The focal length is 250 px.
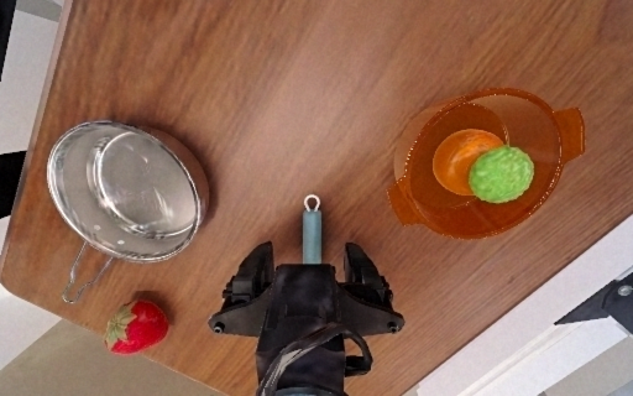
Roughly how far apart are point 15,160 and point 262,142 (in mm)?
280

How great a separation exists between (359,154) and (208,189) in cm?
11.1

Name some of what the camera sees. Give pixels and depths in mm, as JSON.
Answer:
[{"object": "red strawberry", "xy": [134, 335], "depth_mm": 193}, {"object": "white skimmer", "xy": [314, 255], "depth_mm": 185}, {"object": "toy vegetable", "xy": [490, 161], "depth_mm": 129}, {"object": "silver metal pot", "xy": [108, 185], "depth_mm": 188}]

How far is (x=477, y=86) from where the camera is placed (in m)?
0.157

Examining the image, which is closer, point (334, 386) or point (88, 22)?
point (334, 386)

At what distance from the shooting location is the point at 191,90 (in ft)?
0.537

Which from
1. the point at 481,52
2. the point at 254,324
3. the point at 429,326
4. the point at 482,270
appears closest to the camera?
the point at 254,324

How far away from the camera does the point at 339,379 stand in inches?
3.28

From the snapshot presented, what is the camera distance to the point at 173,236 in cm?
19.9

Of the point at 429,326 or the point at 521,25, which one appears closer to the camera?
the point at 521,25

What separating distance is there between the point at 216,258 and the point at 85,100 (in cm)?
14.1

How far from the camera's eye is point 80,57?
15.9cm

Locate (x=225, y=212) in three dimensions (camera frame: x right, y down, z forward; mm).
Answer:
(-70, 11, 193)

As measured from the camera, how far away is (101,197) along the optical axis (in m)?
0.190

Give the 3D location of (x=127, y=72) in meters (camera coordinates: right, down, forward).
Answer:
(-0.121, -0.081, 0.161)

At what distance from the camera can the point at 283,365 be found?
75 millimetres

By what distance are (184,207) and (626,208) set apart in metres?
0.325

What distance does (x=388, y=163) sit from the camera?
0.577 ft
